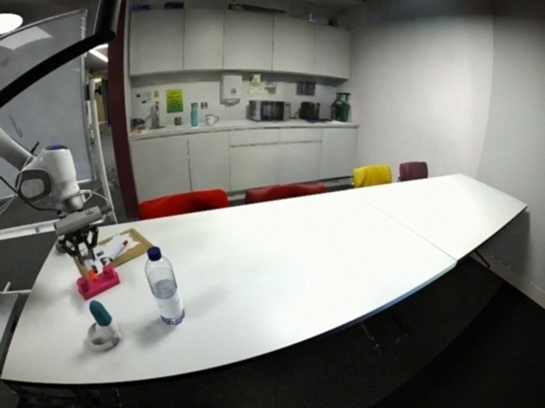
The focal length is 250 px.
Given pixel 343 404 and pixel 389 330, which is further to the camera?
pixel 389 330

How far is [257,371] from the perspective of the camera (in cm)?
109.2

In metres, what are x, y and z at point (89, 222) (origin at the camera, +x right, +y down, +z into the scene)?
(-0.453, 0.046, 0.509)

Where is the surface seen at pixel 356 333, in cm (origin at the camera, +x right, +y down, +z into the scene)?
(50.1, 77.1, 131.2)

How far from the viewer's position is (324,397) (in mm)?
948

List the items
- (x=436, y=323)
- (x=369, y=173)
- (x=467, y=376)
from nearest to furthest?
(x=467, y=376) < (x=436, y=323) < (x=369, y=173)

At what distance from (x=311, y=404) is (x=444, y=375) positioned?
775mm

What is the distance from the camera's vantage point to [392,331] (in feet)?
4.258

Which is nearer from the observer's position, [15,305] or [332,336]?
[15,305]

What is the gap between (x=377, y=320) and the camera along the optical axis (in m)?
1.389

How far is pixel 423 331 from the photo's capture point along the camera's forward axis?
1.257 meters

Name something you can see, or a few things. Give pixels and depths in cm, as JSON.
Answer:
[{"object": "hand controller", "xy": [109, 329], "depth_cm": 43.9}, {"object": "water bottle", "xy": [166, 295], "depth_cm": 49.2}, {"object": "pink holder", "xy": [86, 294], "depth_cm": 56.1}]

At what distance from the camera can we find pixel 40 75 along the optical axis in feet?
0.425

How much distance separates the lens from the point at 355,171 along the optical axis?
174.8 centimetres

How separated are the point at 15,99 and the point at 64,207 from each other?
3.097 feet

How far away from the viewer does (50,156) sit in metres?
0.433

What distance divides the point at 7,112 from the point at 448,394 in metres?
2.708

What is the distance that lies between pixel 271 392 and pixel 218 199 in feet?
3.328
